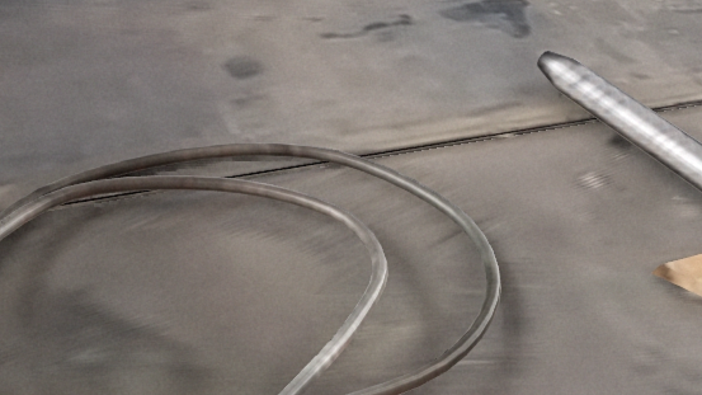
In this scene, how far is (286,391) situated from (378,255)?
0.105 ft

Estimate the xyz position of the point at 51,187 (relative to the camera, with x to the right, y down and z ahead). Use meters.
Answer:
(-0.045, -0.002, 0.159)

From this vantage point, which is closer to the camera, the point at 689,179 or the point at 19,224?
the point at 19,224

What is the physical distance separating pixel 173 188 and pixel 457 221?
0.144ft

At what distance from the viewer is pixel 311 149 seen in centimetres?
17.4

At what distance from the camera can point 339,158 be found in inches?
6.82

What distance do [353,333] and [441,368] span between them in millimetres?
12

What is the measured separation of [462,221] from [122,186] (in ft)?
0.170

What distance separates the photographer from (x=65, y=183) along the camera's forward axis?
16.1 centimetres

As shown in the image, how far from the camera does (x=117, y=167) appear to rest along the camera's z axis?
16.5cm

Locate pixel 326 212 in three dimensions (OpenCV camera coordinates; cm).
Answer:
(-0.4, 0.2, 15.8)

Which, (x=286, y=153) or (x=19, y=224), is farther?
(x=286, y=153)

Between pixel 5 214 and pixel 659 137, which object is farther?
pixel 659 137

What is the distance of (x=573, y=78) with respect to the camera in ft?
0.629

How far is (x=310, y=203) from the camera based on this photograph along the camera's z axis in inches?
6.25

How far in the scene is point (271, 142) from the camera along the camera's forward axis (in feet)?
0.571

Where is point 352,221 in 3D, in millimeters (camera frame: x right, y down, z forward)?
(0, 4, 155)

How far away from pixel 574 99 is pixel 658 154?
0.067 feet

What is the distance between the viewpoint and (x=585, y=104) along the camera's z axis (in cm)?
19.0

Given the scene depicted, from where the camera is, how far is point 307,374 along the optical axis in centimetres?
12.3

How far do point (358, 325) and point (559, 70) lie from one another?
0.272 feet
